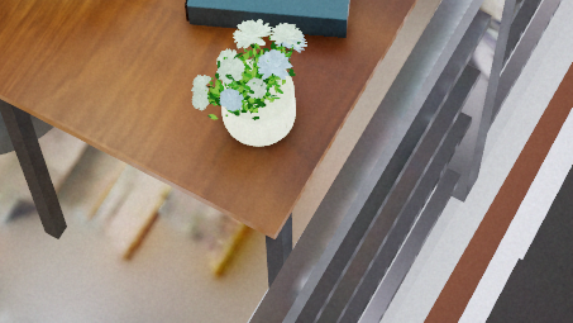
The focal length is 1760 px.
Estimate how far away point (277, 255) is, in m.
2.707
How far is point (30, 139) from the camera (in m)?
2.927
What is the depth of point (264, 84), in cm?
245.9
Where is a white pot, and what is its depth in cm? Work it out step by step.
Pixel: (257, 110)
Edge pixels: (237, 139), (257, 20)
Span in the image = √((257 − 237)² + (139 − 20)²) = 121 px
Physical span ≈ 18.0 cm
Distance = focal length × physical span / span in the image = 1760 × 18.0 / 121 = 261.8 cm
